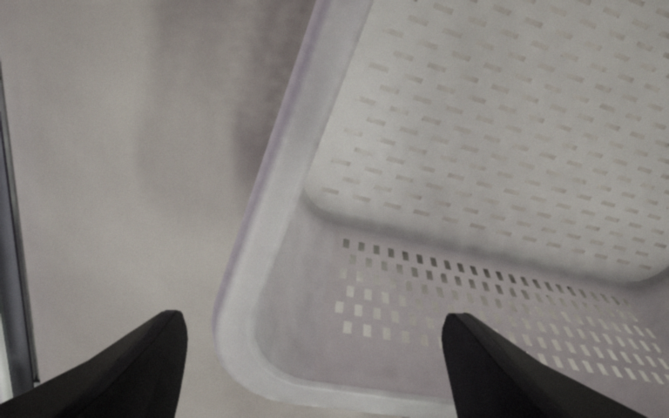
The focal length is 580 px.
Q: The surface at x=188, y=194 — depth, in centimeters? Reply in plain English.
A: Looking through the camera, the surface at x=188, y=194 is about 30.7 cm away.
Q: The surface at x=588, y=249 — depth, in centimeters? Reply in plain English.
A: Looking through the camera, the surface at x=588, y=249 is about 37.9 cm away.
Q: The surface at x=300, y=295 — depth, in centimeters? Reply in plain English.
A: Looking through the camera, the surface at x=300, y=295 is about 27.4 cm away.
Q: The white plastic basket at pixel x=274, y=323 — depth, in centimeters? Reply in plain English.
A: Looking through the camera, the white plastic basket at pixel x=274, y=323 is about 24.9 cm away.
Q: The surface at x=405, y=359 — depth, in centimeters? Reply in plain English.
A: Looking through the camera, the surface at x=405, y=359 is about 27.4 cm away.
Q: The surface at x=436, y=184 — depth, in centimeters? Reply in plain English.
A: Looking through the camera, the surface at x=436, y=184 is about 33.1 cm away.
